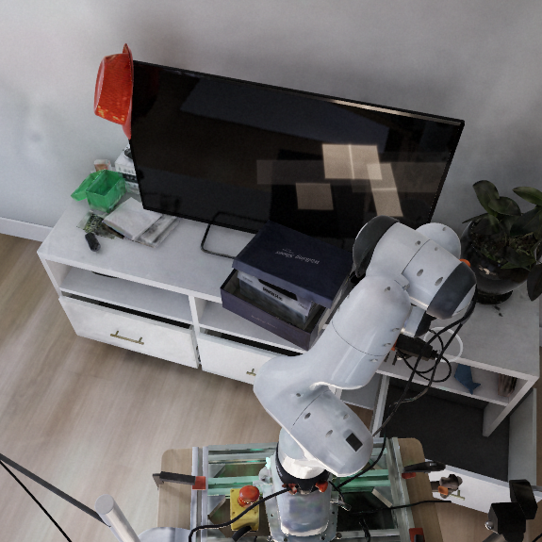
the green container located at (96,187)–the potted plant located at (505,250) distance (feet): 4
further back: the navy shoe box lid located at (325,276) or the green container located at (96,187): green container
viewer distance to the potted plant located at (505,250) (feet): 5
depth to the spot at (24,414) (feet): 7
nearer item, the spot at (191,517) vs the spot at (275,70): spot at (191,517)
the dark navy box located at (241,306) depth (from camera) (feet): 6
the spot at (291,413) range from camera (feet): 3
